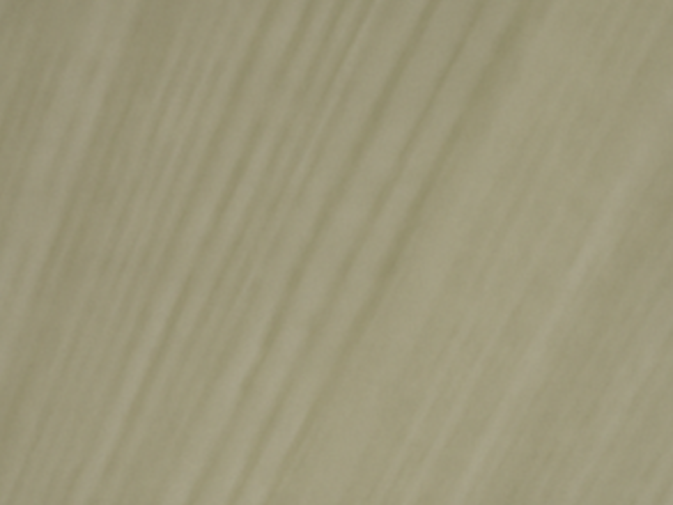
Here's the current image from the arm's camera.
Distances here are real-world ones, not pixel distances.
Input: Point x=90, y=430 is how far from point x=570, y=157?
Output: roughly 101 mm
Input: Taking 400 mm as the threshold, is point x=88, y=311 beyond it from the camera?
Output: Nope
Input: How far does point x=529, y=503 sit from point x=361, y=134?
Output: Best guess: 74 mm.
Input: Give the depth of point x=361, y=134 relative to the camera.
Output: That's 263 mm.
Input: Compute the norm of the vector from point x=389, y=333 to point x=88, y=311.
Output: It comes to 53 mm.
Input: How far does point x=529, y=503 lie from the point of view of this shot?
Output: Roughly 285 mm.
